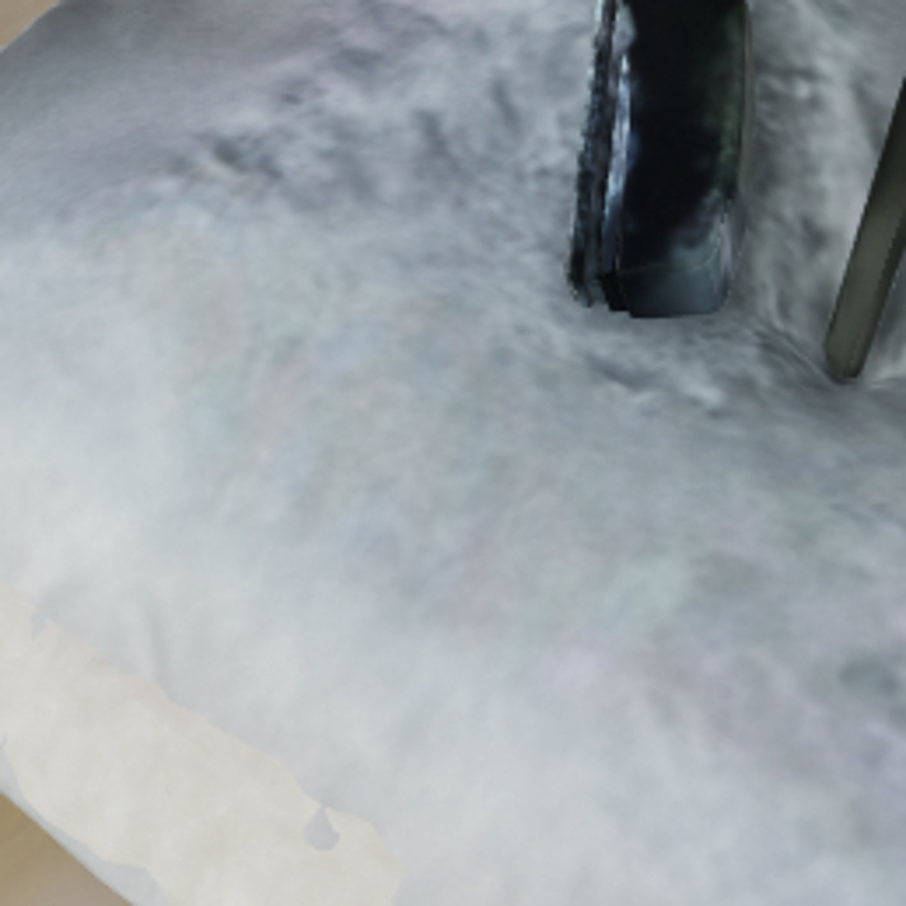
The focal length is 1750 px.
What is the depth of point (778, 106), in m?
0.688
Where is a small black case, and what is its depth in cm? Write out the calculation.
Position in the image: (680, 106)
Edges: (581, 135), (751, 157)
Size in pixels = sqrt((751 - 581)**2 + (157 - 135)**2) = 171 px
Physical size ~ 6.4 cm
Depth = focal length * physical size / size in pixels = 1750 * 6.4 / 171 = 65.5 cm
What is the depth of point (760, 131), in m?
0.679
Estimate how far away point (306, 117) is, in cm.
68.8
